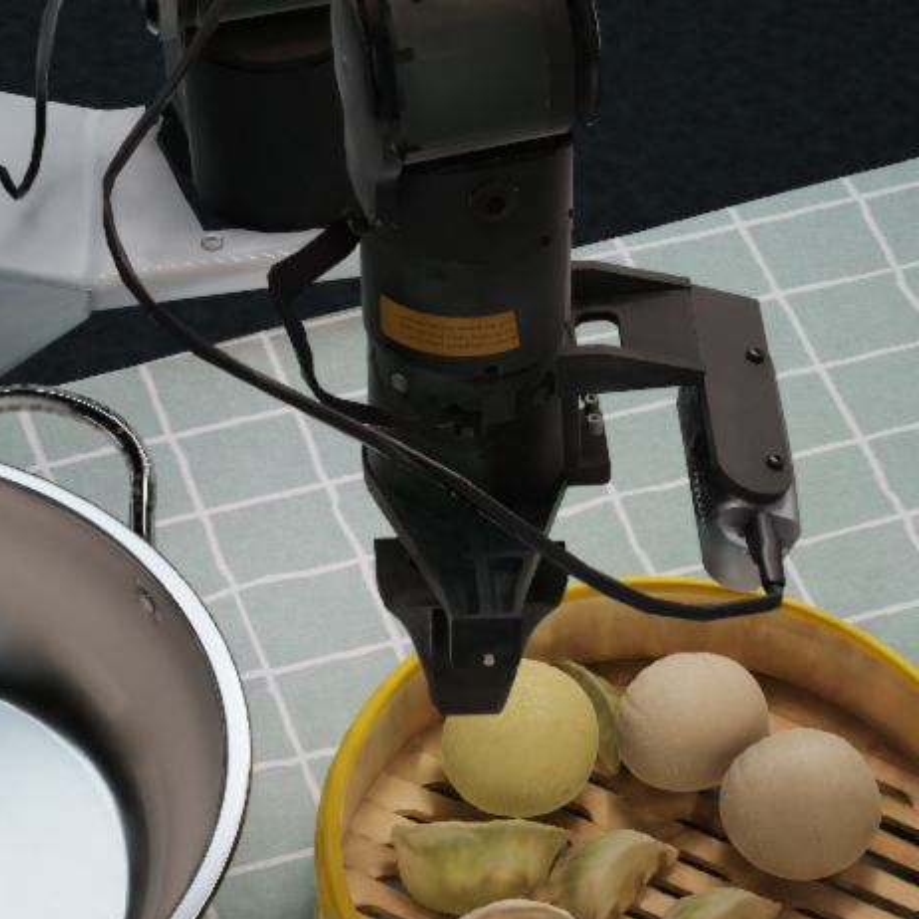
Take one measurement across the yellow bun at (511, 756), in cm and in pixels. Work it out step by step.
Actual size ≈ 5.2 cm
Edge pixels: (462, 795), (588, 696)
Apparent size = √((588 − 462)² + (795 − 696)²) = 160 px
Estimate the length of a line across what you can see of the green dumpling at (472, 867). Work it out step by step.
Actual size ≈ 4.8 cm
Edge pixels: (397, 867), (548, 867)
Apparent size = 548 − 397 = 151 px
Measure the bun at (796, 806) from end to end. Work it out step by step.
Actual size ≈ 5.0 cm
Edge pixels: (730, 840), (870, 769)
Apparent size = √((870 − 730)² + (840 − 769)²) = 157 px
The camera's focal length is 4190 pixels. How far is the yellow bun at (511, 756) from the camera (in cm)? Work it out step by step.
Distance from the camera = focal length × actual size ÷ apparent size = 4190 × 5.2 ÷ 160 = 136.2 cm
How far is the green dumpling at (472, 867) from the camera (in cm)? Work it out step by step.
Distance from the camera = focal length × actual size ÷ apparent size = 4190 × 4.8 ÷ 151 = 133.2 cm
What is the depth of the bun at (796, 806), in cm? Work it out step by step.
Distance from the camera = focal length × actual size ÷ apparent size = 4190 × 5.0 ÷ 157 = 133.4 cm
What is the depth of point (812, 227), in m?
1.594
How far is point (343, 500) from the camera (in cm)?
150.2
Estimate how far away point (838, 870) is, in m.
1.336
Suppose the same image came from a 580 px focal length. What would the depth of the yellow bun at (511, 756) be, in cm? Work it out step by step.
Distance from the camera = focal length × actual size ÷ apparent size = 580 × 5.2 ÷ 160 = 18.9 cm
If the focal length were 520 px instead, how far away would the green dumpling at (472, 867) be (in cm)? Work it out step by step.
Distance from the camera = focal length × actual size ÷ apparent size = 520 × 4.8 ÷ 151 = 16.5 cm
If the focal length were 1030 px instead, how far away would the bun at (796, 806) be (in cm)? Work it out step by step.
Distance from the camera = focal length × actual size ÷ apparent size = 1030 × 5.0 ÷ 157 = 32.8 cm
